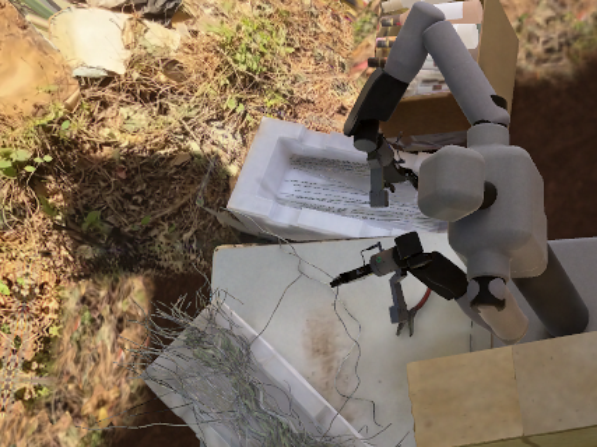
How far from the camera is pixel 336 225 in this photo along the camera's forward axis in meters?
5.42

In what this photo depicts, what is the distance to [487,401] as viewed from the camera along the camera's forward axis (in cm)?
389.2

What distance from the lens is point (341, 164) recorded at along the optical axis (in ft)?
18.39

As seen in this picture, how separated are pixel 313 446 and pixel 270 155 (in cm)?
139.3

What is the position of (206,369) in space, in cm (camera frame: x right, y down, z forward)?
(-23.9, 37.9, 463.5)

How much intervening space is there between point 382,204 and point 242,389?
58.5cm

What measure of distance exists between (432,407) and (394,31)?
6.198ft

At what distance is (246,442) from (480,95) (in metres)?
1.03

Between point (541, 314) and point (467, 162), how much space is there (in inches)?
37.79

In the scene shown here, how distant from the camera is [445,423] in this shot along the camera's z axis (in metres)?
3.91

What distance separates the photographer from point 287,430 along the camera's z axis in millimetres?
4456

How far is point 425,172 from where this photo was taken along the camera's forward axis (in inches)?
159.08

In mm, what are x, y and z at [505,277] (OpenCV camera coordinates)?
(477, 124, 4116)

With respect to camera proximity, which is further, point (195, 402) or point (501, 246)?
point (195, 402)

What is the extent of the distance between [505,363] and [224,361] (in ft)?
2.93

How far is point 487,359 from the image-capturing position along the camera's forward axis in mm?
3915

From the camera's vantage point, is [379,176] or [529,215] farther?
[379,176]

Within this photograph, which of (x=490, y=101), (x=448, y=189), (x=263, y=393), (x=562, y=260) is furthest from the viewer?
(x=562, y=260)

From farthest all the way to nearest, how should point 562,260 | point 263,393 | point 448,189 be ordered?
point 562,260 → point 263,393 → point 448,189

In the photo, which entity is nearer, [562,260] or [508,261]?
[508,261]

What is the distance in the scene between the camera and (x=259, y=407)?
4.51 metres

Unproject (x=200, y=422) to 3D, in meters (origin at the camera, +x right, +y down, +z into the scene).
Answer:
(-0.247, 0.502, 4.503)

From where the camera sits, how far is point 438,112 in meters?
5.28
